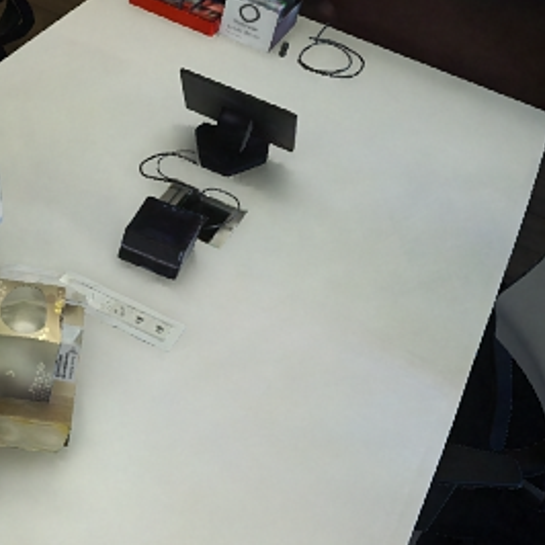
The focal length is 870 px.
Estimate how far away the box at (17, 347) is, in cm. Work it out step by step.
True span: about 16.5 cm
Endpoints: (12, 397), (26, 282)
Apparent span = sqrt((26 - 12)^2 + (397 - 282)^2) = 116 px
Depth = focal length * true span / apparent span = 870 * 16.5 / 116 = 123.8 cm
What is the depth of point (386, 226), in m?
1.805
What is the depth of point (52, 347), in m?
1.182
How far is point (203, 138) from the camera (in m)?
1.885
